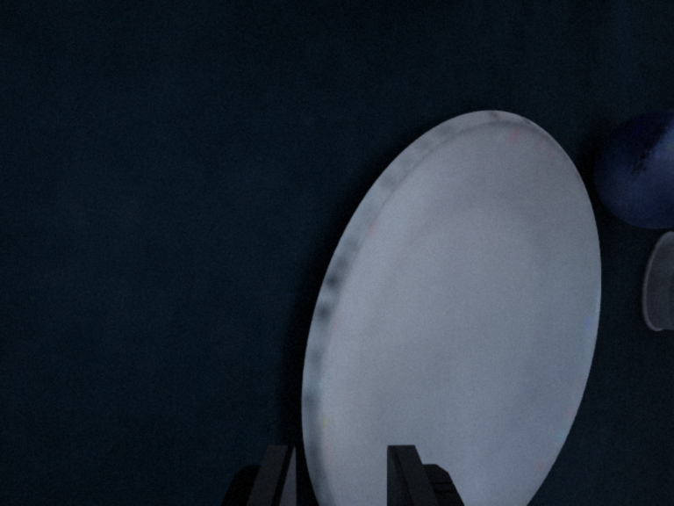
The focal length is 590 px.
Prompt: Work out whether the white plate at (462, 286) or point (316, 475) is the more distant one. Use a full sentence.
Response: When the white plate at (462, 286) and point (316, 475) are compared by camera distance, the farther is the white plate at (462, 286).

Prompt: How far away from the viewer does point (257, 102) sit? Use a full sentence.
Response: Judging by eye, point (257, 102) is 185 mm from the camera.

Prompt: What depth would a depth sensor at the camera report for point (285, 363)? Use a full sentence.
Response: The distance between the lens and point (285, 363) is 207 mm.

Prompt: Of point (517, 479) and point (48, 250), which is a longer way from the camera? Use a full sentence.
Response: Depth comparison of point (517, 479) and point (48, 250): the farther is point (517, 479).

